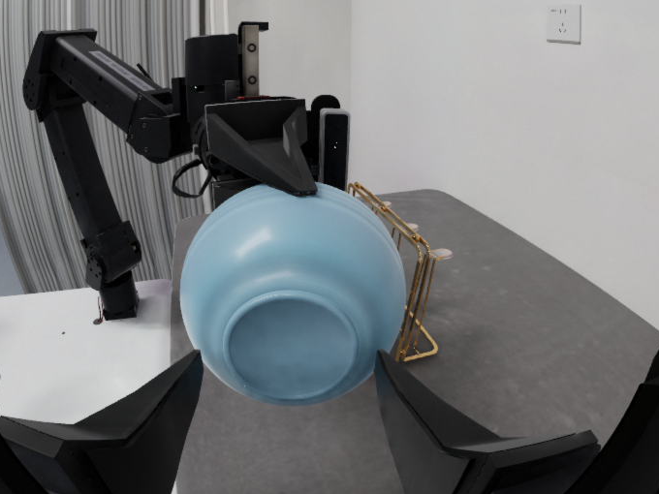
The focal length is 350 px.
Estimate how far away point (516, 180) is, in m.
0.755
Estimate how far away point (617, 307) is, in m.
0.474
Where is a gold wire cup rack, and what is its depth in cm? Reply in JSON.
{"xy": [415, 238], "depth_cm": 37.2}
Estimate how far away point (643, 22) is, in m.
0.345
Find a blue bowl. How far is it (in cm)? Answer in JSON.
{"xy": [294, 318], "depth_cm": 13.1}
